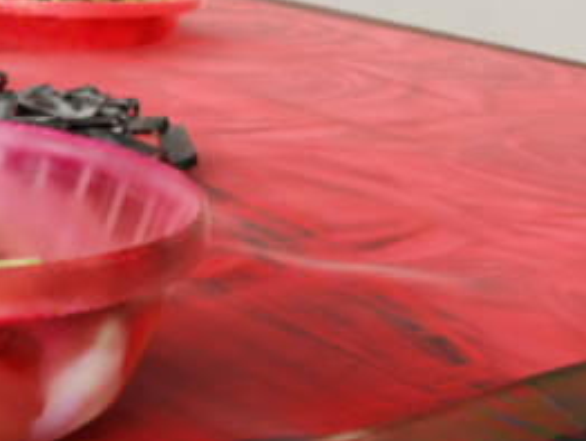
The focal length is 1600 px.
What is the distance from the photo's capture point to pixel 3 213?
0.453 meters

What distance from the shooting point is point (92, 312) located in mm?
334

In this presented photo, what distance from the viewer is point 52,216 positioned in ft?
1.465

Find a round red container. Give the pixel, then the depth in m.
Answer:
(72, 19), 0.915 m

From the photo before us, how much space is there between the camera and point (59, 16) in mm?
899

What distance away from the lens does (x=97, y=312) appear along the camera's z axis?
0.335 meters

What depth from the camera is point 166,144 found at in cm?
66.8
